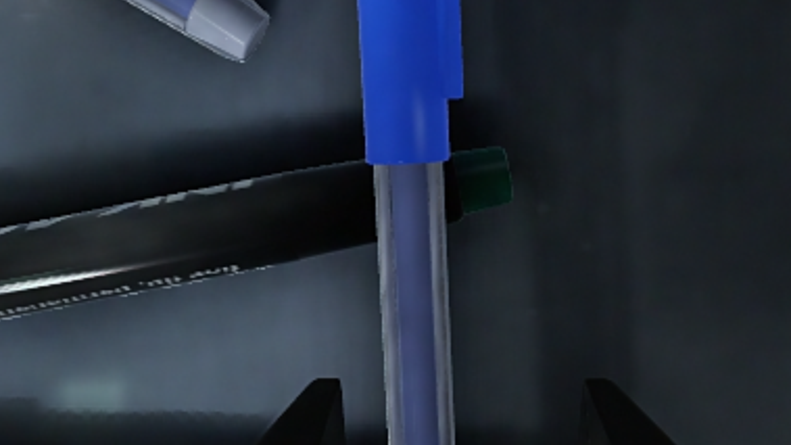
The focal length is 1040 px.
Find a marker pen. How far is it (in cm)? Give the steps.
Pixel: (207, 249)
Opposite edges: (105, 209), (122, 296)
Apparent size = √((122 - 105)² + (296 - 209)²) = 89 px
True size ≈ 1.2 cm
Depth = focal length · true size / apparent size = 1040 · 1.2 / 89 = 14.0 cm
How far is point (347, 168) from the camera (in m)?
0.138
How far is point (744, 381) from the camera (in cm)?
15.3
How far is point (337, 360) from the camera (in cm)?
15.1
